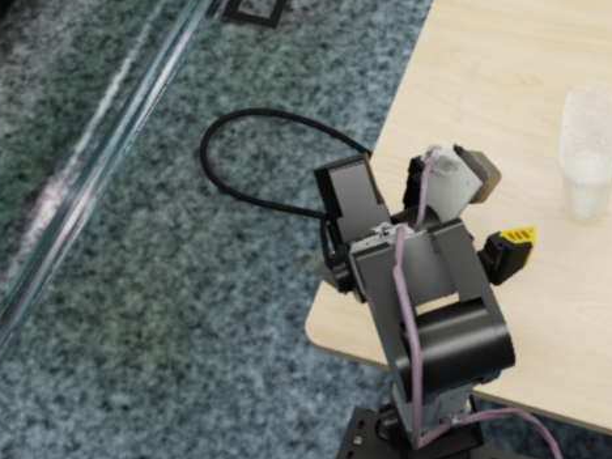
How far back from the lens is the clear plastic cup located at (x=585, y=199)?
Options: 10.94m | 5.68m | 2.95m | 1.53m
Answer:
1.53m
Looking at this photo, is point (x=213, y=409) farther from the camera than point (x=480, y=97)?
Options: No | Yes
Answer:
Yes
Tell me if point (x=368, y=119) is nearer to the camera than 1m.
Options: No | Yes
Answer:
No
